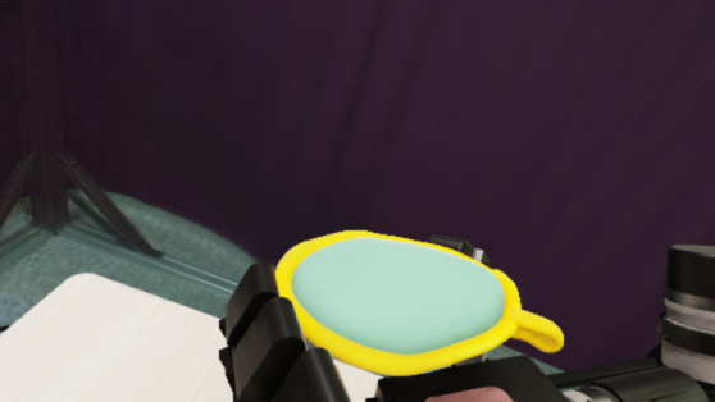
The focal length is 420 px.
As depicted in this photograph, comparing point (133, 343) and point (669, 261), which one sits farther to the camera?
point (133, 343)

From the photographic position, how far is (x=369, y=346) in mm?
182

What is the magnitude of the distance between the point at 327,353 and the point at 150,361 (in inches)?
17.73

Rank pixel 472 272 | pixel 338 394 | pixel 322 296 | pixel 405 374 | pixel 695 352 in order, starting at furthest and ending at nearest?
1. pixel 695 352
2. pixel 472 272
3. pixel 322 296
4. pixel 405 374
5. pixel 338 394

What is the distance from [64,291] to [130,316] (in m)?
0.09

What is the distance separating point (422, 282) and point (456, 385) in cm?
12.7

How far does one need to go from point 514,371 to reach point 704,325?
16.0 cm

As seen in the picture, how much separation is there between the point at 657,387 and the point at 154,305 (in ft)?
1.87

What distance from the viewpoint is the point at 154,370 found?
0.51m

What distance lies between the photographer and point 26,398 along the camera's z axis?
0.44 meters

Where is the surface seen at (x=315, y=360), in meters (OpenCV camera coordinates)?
(-0.015, 0.057, 0.151)

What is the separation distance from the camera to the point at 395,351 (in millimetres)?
182

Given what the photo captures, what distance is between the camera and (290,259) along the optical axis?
238 millimetres

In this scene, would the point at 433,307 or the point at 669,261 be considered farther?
the point at 669,261

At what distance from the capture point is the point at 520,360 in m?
0.32

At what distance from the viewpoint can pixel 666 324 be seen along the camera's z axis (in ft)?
1.14

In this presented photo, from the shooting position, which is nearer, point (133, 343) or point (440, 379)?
point (440, 379)

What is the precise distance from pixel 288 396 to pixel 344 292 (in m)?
0.06

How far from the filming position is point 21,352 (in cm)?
47.9

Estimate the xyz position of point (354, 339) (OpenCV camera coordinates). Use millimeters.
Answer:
(-1, 61, 183)

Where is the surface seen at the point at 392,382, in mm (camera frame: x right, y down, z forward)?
(24, 124, 285)

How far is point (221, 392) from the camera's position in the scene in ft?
1.66

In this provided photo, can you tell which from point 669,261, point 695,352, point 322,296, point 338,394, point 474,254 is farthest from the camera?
point 669,261
